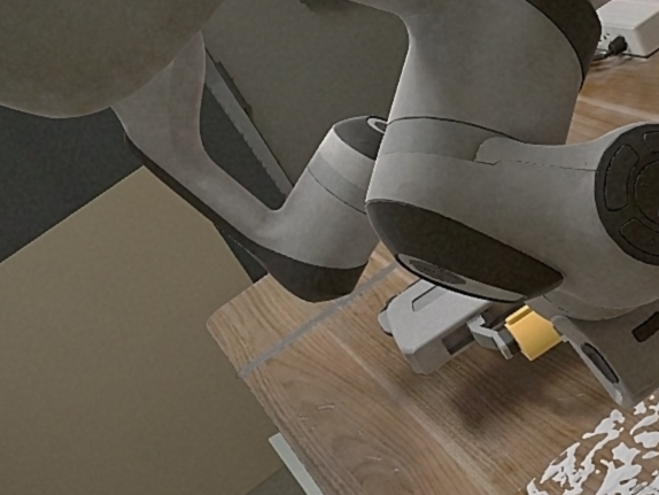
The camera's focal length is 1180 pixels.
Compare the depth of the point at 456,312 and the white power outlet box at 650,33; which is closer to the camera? the point at 456,312
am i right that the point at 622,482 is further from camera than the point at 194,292 no
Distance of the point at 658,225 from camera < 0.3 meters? no
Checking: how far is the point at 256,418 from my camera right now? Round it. 2.9 meters
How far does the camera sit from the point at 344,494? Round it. 1.1 meters
